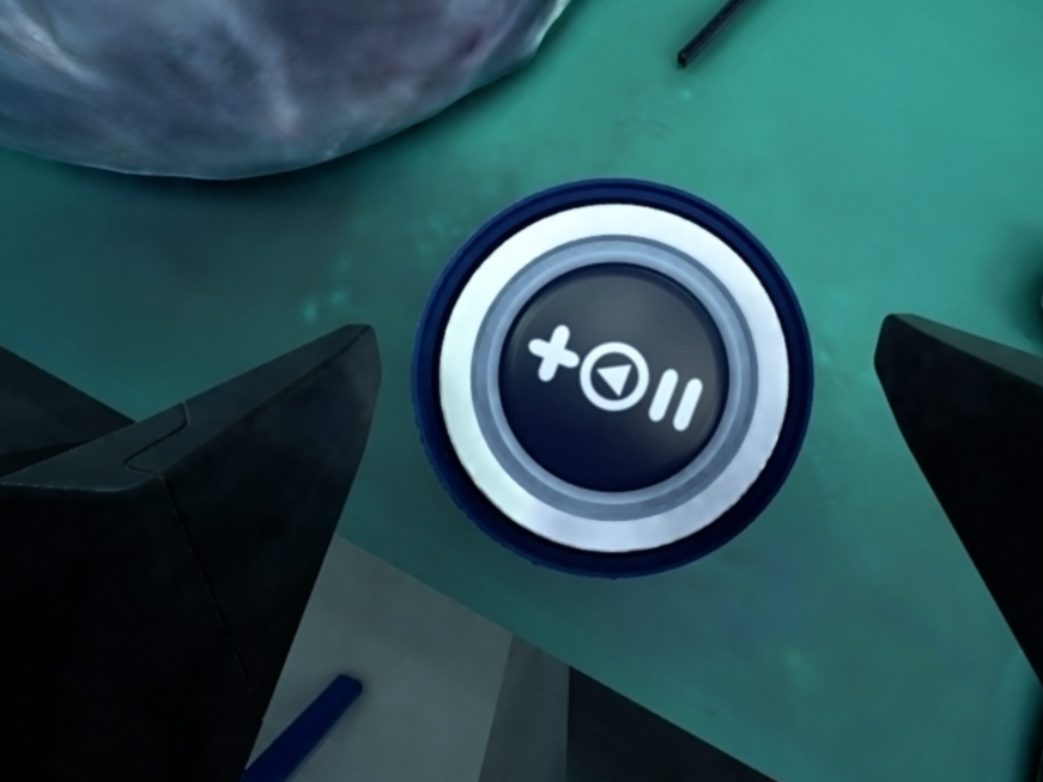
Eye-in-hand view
For the dark blue cylinder, is its width over 2 in? Return a boolean.
Answer: true
Camera-to-dark blue cylinder range?
Answer: From the lens, the dark blue cylinder is about 5.3 in away.
